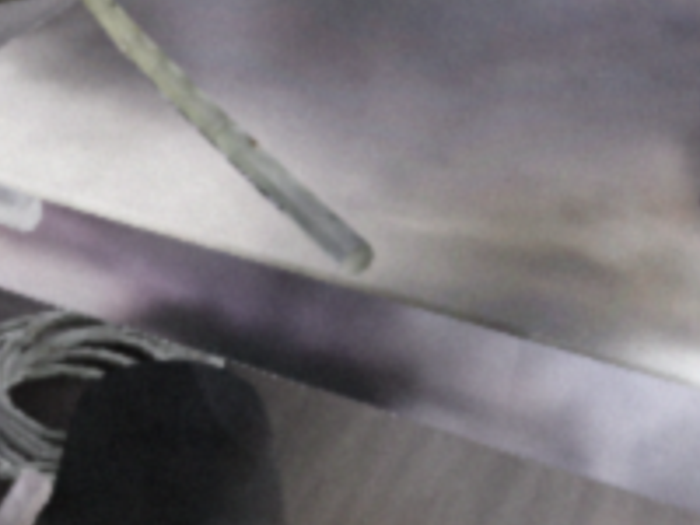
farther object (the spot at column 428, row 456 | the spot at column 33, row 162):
The spot at column 428, row 456.
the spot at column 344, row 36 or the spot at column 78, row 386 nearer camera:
The spot at column 344, row 36.
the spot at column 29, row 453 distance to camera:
102.8 centimeters.
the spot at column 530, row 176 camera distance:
18.1 centimeters.
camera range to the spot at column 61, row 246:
17.2 centimeters.
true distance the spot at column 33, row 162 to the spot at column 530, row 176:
8.7 centimeters.
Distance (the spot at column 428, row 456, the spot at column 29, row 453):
42.5 centimeters.
